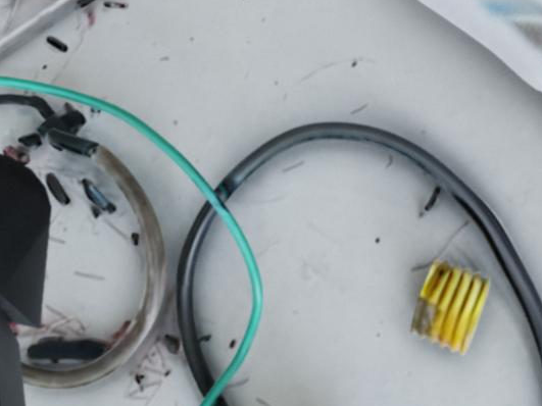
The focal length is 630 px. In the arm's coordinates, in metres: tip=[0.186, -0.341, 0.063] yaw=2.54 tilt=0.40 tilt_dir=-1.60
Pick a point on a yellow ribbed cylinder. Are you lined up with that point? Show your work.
Yellow ribbed cylinder: pixel (452, 301)
Spot straight below the gripper: (427, 353)
Offset right in the image ≈ 0.010 m
Offset up in the image ≈ 0.017 m
Image right, in the arm's axes = (cos(yaw), sin(yaw)) = (cos(2.54), sin(2.54)) = (-0.824, 0.566)
Image up, in the arm's axes = (-sin(yaw), cos(yaw)) = (-0.566, -0.824)
Move = offset right × image right + offset up × image up = 0.010 × (-0.824, 0.566) + 0.017 × (-0.566, -0.824) = (-0.018, -0.008) m
Goal = tip + move = (0.186, -0.341) + (-0.018, -0.008) = (0.168, -0.349) m
Length of the move = √((-0.018)² + (-0.008)²) = 0.01970 m
Lined up (within 0.02 m)? 0.01970 < 0.02, so yes
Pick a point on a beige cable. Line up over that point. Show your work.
Beige cable: pixel (151, 295)
Spot straight below the gripper: (427, 353)
Offset right in the image ≈ -0.100 m
Offset up in the image ≈ 0.020 m
Image right, in the arm's axes = (cos(yaw), sin(yaw)) = (cos(2.54), sin(2.54)) = (-0.824, 0.566)
Image up, in the arm's axes = (-sin(yaw), cos(yaw)) = (-0.566, -0.824)
Move = offset right × image right + offset up × image up = -0.100 × (-0.824, 0.566) + 0.020 × (-0.566, -0.824) = (0.071, -0.073) m
Goal = tip + move = (0.186, -0.341) + (0.071, -0.073) = (0.257, -0.414) m
Length of the move = √(0.071² + (-0.073)²) = 0.102 m
Already lined up (within 0.02 m)? 0.102 ≥ 0.02, so no
